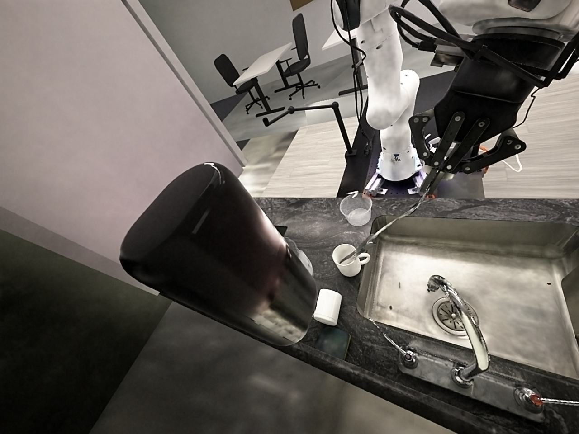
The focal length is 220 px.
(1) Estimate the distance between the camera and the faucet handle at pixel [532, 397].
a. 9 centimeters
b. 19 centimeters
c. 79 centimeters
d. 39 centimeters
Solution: d. 39 centimeters
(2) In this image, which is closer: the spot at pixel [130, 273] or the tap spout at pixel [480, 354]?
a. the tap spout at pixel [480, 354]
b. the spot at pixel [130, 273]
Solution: b. the spot at pixel [130, 273]
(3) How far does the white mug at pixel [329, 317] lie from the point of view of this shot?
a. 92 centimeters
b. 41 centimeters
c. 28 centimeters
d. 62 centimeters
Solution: d. 62 centimeters
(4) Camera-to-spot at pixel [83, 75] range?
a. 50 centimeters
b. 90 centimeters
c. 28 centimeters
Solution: c. 28 centimeters
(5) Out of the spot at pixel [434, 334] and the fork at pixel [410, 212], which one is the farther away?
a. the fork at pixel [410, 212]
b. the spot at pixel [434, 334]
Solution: b. the spot at pixel [434, 334]
